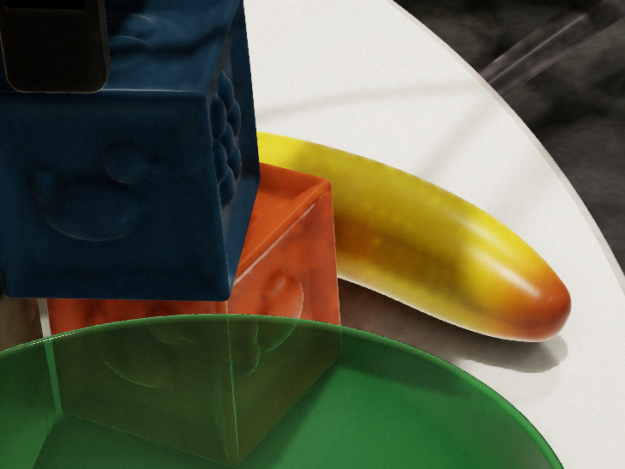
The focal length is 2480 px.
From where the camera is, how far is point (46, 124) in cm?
55.7

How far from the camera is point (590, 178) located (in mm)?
2085

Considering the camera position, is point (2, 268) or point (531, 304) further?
point (531, 304)

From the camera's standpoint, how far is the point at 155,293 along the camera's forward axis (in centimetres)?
57.5

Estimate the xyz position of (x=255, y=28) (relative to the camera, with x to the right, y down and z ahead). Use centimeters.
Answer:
(-1.8, -6.6, 79.7)

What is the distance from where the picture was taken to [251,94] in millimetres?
602

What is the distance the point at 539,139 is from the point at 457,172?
1.438 m

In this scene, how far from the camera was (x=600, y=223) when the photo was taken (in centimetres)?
202.6

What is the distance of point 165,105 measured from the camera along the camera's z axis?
1.793 feet

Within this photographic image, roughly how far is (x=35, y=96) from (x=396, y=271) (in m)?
0.129

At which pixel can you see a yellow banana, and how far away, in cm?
(444, 239), 63.5 cm

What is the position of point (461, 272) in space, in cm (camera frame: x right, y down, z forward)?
(3.8, 1.0, 63.1)

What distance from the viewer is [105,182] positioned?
562 millimetres

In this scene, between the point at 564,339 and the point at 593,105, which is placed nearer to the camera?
the point at 564,339

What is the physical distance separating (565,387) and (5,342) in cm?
14.4

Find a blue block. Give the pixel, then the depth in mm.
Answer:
(57, 201), 565 mm

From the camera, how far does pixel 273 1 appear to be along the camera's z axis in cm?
81.2

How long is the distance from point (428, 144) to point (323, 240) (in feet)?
0.380

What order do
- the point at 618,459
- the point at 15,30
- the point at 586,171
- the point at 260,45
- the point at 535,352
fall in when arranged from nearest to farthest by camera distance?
the point at 15,30
the point at 618,459
the point at 535,352
the point at 260,45
the point at 586,171
